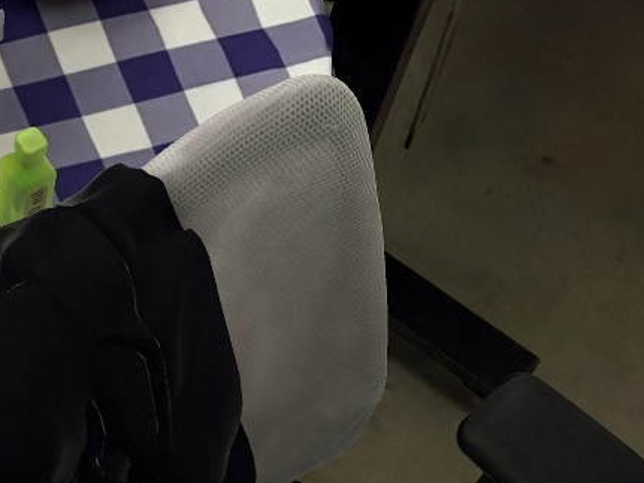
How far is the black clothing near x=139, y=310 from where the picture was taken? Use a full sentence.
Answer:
The picture puts the black clothing near x=139, y=310 at a depth of 144 cm.
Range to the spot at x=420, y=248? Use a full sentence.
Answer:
The spot at x=420, y=248 lies at roughly 276 cm from the camera.
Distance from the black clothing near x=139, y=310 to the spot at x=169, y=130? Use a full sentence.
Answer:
The black clothing near x=139, y=310 lies at a distance from the spot at x=169, y=130 of about 47 cm.
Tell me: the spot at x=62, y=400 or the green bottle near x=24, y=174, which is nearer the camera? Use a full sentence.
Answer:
In this photo, of the spot at x=62, y=400 and the green bottle near x=24, y=174, the one closer to the camera is the spot at x=62, y=400.
